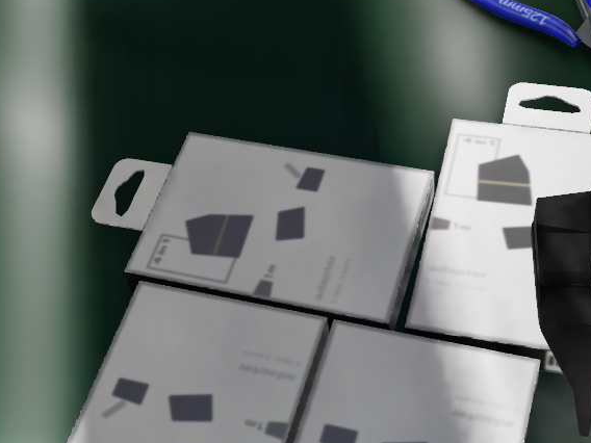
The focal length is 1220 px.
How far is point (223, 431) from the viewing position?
0.531 metres

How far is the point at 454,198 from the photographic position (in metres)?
0.602

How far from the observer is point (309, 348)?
554mm

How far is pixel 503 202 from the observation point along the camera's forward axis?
59.8 centimetres

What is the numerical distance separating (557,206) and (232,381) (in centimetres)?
17.3

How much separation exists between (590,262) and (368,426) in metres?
0.140

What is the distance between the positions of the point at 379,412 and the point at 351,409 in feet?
0.040

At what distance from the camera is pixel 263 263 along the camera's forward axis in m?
0.587

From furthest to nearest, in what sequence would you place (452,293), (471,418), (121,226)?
(121,226), (452,293), (471,418)

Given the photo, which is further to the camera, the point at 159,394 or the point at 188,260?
the point at 188,260

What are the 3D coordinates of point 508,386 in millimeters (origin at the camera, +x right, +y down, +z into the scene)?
(92, 72, 533)

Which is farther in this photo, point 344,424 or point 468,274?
point 468,274

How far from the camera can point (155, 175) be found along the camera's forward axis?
0.627 metres

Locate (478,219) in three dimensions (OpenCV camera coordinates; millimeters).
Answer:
(88, -1, 592)

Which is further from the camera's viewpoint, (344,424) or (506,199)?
(506,199)

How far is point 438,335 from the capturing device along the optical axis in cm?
55.6

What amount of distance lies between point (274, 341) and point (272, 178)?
0.325ft

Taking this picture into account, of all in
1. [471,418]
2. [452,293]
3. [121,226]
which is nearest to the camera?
[471,418]

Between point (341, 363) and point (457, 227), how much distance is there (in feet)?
0.308

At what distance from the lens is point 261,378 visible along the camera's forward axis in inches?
21.53

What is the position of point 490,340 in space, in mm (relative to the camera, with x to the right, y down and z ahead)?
(87, 53, 549)

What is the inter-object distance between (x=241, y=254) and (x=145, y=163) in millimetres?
81

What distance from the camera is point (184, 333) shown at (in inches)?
22.27
